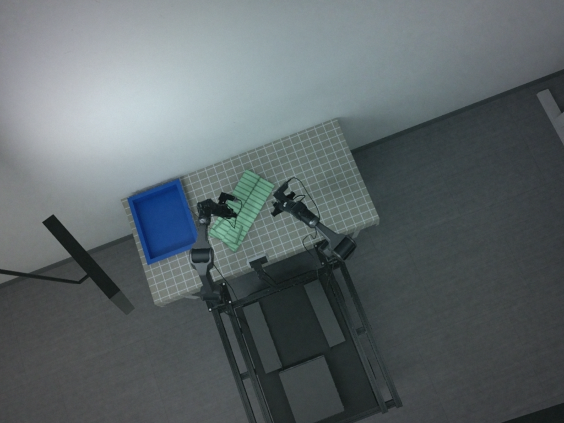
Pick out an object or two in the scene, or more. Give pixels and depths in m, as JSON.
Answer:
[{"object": "tub", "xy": [174, 225], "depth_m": 2.538}, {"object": "dark grey box", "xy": [315, 376], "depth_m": 2.294}]

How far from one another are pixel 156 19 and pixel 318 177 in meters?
1.324

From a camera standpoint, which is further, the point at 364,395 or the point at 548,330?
the point at 548,330

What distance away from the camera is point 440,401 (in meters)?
2.976

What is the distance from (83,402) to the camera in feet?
10.210

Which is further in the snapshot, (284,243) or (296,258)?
(296,258)

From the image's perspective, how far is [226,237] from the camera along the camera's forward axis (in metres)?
2.498

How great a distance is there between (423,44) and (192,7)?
1.177 metres

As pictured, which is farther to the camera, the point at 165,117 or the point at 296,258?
the point at 296,258

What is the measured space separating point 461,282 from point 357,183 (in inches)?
44.19

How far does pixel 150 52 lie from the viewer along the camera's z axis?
1525 mm

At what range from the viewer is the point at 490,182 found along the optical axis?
323.8cm

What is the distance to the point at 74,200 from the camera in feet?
7.828

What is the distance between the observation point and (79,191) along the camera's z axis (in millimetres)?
2319

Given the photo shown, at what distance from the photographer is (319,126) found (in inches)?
102.56

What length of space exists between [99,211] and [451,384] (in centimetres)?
230.0

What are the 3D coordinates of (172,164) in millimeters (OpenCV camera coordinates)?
(-540, -229, 2416)

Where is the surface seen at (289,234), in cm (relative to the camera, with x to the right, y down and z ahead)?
(4.0, 11.6, 249.4)
